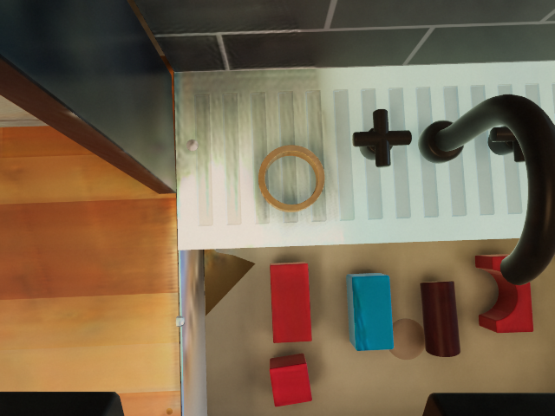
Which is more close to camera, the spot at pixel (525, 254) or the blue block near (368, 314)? The spot at pixel (525, 254)
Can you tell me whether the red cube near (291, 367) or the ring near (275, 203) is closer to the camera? The ring
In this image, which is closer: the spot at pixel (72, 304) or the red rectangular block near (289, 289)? The spot at pixel (72, 304)
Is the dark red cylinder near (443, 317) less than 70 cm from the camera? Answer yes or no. Yes
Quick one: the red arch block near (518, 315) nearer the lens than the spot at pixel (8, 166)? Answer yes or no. No
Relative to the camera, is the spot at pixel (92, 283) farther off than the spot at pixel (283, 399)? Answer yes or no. No
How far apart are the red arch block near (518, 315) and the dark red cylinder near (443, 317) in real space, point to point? About 5.8 cm
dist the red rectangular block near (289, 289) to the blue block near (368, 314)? About 6.4 cm
